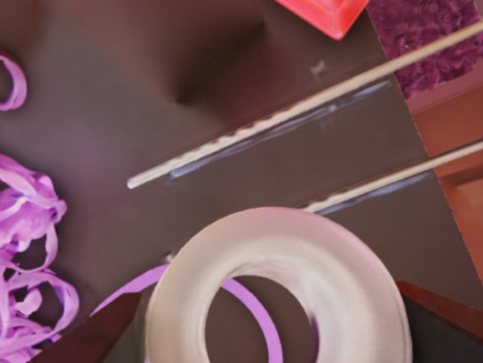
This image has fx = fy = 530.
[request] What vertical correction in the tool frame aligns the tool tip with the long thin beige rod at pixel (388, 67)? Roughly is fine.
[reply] 0.04 m up.
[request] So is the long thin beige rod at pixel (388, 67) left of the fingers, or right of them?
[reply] right
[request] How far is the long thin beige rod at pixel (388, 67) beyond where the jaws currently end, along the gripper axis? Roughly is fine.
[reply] 0.14 m in the pointing direction.
